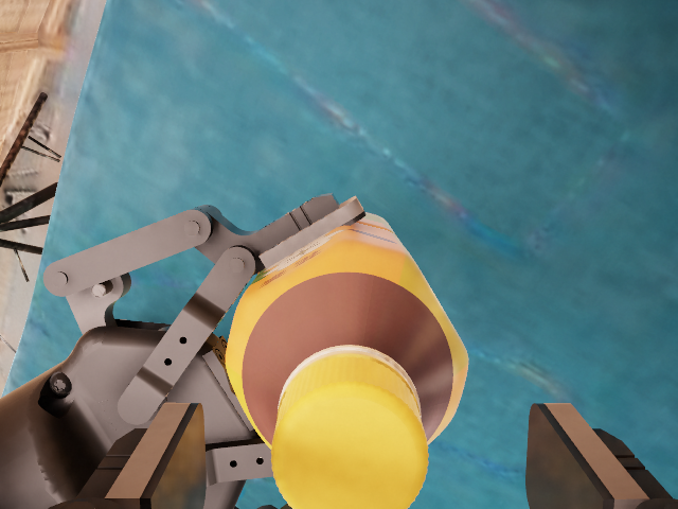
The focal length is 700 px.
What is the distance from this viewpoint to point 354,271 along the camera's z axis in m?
0.178

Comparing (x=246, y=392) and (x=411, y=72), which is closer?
(x=246, y=392)

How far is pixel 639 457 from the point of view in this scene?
1.409ft

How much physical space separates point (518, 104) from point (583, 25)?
0.166 feet

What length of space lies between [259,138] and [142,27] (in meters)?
0.106

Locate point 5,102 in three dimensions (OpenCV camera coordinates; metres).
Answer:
(-0.670, -0.306, 1.408)

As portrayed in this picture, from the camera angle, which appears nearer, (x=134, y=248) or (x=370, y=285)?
(x=370, y=285)

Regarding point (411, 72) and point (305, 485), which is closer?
point (305, 485)

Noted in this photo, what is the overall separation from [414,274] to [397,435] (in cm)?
6.4

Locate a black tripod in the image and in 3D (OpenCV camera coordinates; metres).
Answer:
[29, 203], at (-0.582, -0.097, 1.316)

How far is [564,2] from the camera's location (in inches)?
14.06

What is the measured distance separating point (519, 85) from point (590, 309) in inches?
5.35

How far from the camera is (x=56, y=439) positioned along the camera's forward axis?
225 mm

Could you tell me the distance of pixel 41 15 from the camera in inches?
52.87

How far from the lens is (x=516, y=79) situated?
379 millimetres

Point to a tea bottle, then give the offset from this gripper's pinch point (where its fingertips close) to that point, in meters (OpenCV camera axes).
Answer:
(286, 328), offset (-0.018, -0.020, 0.035)

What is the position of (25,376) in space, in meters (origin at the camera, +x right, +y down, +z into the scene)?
(-0.281, 0.110, 0.628)

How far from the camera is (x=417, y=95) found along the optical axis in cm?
40.3

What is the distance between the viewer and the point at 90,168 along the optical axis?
514 millimetres
